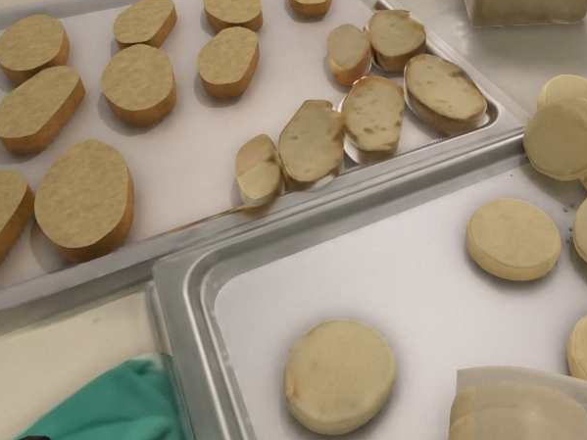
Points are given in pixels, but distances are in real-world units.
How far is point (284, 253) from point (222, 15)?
10.45 inches

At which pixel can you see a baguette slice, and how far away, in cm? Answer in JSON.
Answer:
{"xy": [68, 194], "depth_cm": 34.1}

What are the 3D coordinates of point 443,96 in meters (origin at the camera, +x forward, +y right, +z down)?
(0.375, 0.109, -0.090)

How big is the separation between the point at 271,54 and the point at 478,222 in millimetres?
247

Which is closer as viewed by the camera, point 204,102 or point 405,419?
point 405,419

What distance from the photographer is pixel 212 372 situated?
0.871 feet

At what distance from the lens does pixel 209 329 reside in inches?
11.26

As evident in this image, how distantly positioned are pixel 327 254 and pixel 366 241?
2.4 centimetres

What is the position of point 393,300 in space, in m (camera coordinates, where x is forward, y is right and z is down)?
(0.288, 0.054, 0.043)

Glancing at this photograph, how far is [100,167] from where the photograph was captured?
13.96 inches

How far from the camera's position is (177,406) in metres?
0.26

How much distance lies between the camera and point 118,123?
407mm

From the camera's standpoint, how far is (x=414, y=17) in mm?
454

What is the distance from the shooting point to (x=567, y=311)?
0.891 ft

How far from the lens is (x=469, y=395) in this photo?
0.678 ft

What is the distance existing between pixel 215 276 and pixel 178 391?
0.06 metres

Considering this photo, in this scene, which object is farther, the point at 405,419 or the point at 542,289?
the point at 542,289

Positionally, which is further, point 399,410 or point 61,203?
point 61,203
